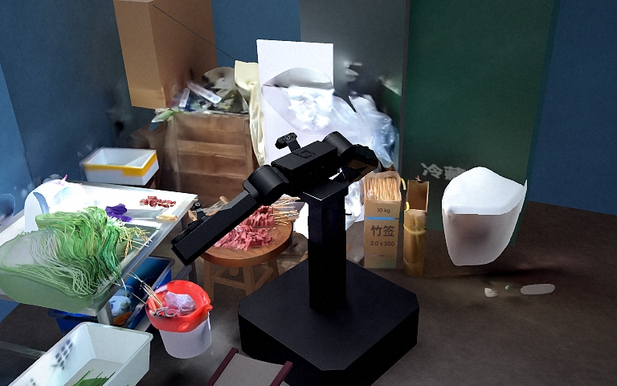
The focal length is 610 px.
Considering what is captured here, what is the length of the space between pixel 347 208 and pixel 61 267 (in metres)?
1.553

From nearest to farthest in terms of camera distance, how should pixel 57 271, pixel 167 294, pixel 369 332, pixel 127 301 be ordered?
pixel 57 271, pixel 369 332, pixel 167 294, pixel 127 301

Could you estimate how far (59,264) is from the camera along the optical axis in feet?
7.334

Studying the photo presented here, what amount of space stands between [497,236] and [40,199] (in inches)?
85.64

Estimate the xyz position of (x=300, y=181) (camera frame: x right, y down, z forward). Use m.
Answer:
(-0.032, -0.044, 2.306)

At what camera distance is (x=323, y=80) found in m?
3.043

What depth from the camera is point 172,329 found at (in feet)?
8.512

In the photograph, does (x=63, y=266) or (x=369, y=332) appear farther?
(x=369, y=332)

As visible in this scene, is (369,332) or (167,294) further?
(167,294)

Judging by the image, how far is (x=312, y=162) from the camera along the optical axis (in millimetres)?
2323

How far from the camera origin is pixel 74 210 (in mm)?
2713

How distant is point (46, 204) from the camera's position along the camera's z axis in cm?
253.5

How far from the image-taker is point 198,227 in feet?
7.075

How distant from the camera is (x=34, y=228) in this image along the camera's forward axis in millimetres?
2515

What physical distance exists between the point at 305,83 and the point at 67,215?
1310 millimetres

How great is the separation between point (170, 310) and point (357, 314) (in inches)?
31.18

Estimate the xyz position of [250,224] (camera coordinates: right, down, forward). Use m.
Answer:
(-0.282, 0.154, 2.965)
